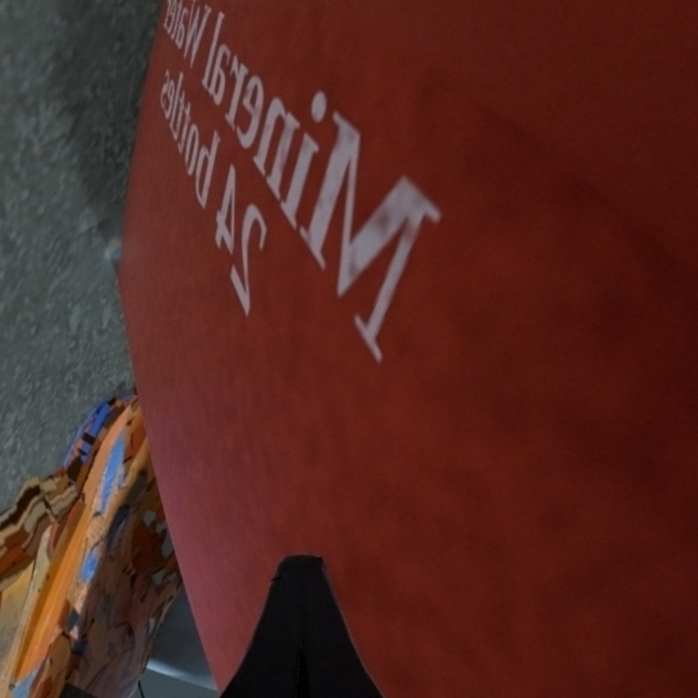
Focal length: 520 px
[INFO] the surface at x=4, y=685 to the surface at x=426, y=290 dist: 17 in
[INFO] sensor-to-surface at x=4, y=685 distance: 11 in
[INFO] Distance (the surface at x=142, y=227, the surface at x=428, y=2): 9 in
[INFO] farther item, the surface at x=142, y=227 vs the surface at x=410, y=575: The surface at x=142, y=227
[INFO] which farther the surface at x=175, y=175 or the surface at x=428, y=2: The surface at x=175, y=175
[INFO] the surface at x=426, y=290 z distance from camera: 3 in
